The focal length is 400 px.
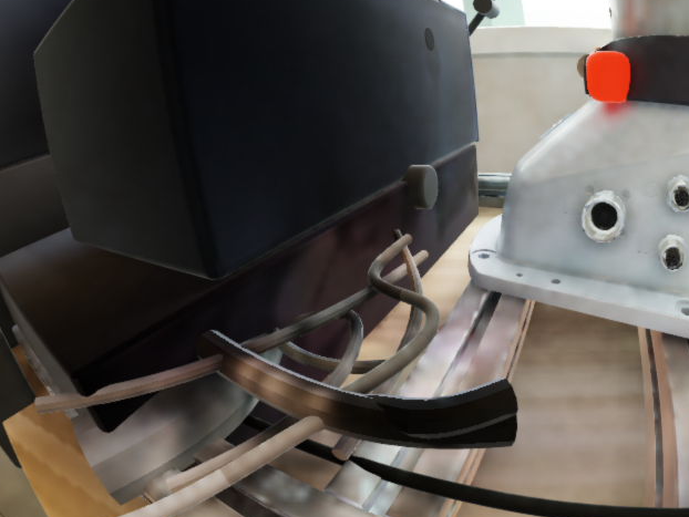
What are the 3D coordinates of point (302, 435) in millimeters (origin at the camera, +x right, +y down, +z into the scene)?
(-12, 53, 109)

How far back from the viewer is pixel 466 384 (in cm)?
15.4

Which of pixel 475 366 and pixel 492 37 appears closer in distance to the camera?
pixel 475 366

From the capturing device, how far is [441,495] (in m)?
0.105

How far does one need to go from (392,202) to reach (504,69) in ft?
2.360

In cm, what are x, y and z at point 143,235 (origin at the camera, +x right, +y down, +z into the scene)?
(-10.0, -1.1, 17.9)

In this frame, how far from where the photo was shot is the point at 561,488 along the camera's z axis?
131mm

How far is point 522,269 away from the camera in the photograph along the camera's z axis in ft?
0.713

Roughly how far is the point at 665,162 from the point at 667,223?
31 millimetres

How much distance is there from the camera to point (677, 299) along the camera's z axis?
155 mm

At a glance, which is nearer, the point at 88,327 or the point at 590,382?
the point at 88,327

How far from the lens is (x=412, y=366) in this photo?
0.746 ft

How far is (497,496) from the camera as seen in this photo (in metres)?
0.095

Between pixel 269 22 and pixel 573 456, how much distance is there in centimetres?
24.2

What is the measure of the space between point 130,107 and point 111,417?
12.6cm

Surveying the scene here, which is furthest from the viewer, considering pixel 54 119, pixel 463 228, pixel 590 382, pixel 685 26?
pixel 463 228

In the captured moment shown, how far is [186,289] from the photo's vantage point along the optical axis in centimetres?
15.7

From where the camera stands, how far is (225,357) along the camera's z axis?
13.5 cm

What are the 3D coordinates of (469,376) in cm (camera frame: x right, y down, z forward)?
(5.3, 5.0, 15.8)

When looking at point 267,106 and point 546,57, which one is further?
point 546,57

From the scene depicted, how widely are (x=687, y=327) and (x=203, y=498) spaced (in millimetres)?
213

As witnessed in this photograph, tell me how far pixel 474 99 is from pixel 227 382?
414 mm

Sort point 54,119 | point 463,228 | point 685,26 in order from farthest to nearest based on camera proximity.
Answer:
point 463,228 → point 54,119 → point 685,26
